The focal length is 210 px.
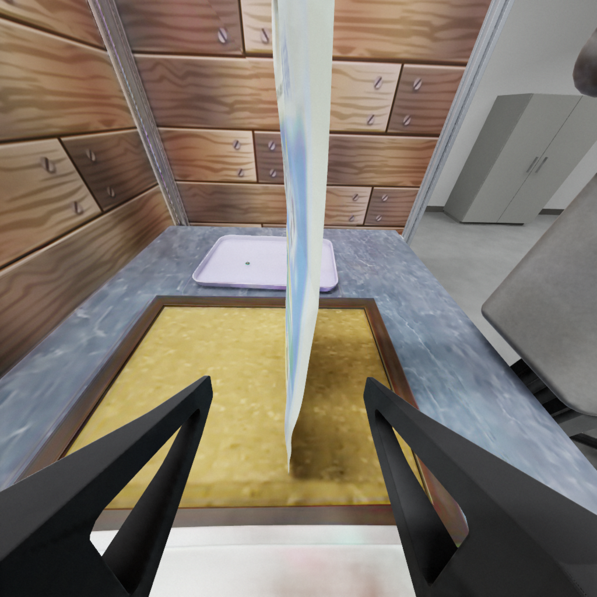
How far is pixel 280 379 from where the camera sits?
0.890 feet

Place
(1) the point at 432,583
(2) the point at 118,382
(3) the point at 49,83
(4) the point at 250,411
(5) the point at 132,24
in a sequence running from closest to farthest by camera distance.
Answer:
(1) the point at 432,583 < (4) the point at 250,411 < (2) the point at 118,382 < (3) the point at 49,83 < (5) the point at 132,24

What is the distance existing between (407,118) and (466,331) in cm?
55.0

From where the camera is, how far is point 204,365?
28.2 centimetres

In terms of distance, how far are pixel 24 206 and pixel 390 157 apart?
2.533 ft

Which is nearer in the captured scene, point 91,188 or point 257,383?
point 257,383

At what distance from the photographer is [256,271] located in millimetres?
469

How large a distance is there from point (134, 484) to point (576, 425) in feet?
2.07

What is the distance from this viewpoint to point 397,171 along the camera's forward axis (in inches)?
24.17

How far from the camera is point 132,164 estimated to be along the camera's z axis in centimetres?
50.3

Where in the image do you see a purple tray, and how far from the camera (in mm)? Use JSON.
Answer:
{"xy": [215, 268], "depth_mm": 473}

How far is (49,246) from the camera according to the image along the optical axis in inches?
13.14

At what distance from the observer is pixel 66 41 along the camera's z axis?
358 mm

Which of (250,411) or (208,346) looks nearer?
(250,411)

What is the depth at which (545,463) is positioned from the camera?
225mm

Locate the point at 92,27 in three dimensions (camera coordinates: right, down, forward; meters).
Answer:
(-0.401, -0.527, 0.402)

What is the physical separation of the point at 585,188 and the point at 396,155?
0.47 m

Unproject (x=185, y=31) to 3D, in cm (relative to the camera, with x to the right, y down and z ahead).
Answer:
(-23.7, -56.0, 43.5)
